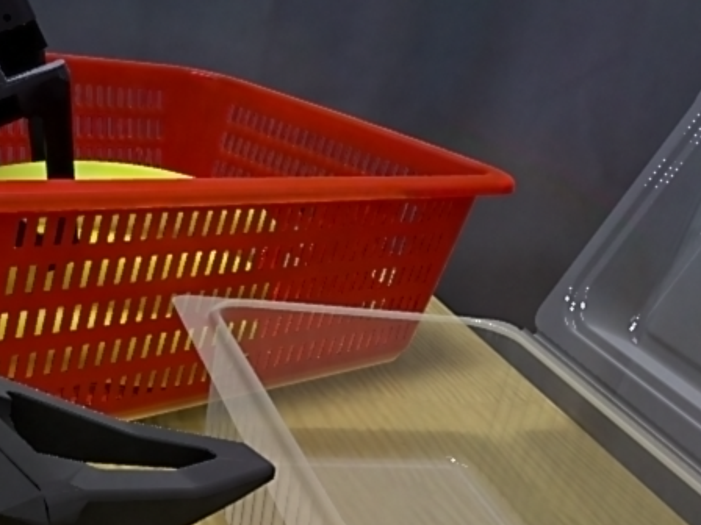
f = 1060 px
Please tell me the depth of the point at x=102, y=225 as seen from the camera. Give it in centimetres. Round it. roughly 38 cm
Tell which is farther away: the point at x=201, y=505 or the point at x=607, y=14. the point at x=607, y=14
From the camera, how far is the point at x=96, y=24? Give it in centimetres. Round it. roughly 73 cm
Tell me how far into the scene the point at x=63, y=13 sits, measured from the camera. Give it in centimetres. Round it. roughly 72 cm
